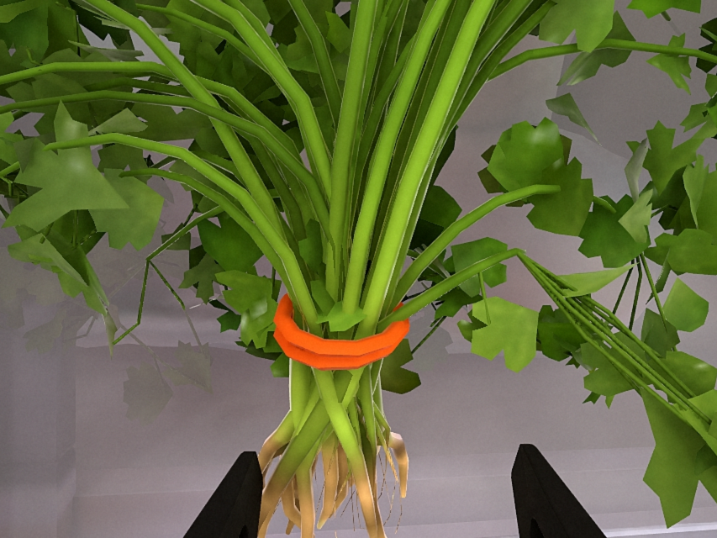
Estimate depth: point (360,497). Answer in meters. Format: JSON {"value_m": 0.117}
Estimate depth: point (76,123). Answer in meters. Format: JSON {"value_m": 0.097}
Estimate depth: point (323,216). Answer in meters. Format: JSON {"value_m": 0.097}
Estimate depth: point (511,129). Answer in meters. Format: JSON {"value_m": 0.110}
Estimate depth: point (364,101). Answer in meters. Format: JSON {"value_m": 0.094}
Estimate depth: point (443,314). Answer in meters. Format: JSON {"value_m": 0.135}
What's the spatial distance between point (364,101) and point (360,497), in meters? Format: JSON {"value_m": 0.093}
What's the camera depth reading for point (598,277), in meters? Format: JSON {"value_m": 0.094}
